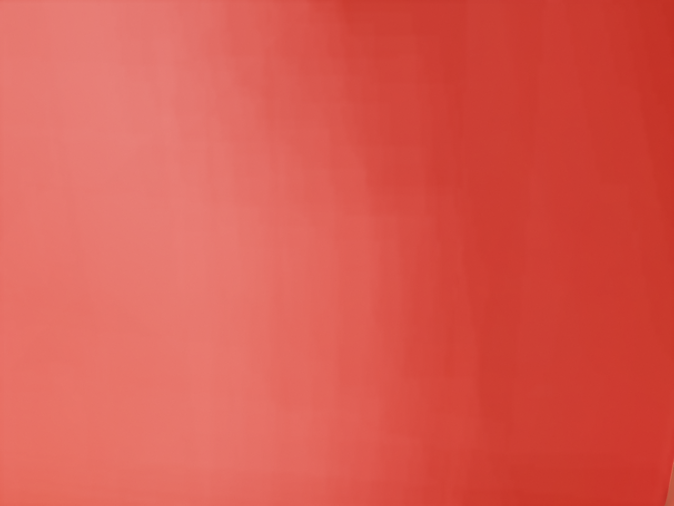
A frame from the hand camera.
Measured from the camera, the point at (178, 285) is 5 cm away.
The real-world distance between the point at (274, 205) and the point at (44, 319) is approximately 2 cm.
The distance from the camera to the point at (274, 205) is 5 cm.
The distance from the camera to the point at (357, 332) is 5 cm.
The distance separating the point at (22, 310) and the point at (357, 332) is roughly 3 cm.
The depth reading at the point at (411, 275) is 5 cm.
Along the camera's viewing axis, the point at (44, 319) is 6 cm out.
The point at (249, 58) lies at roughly 5 cm from the camera.
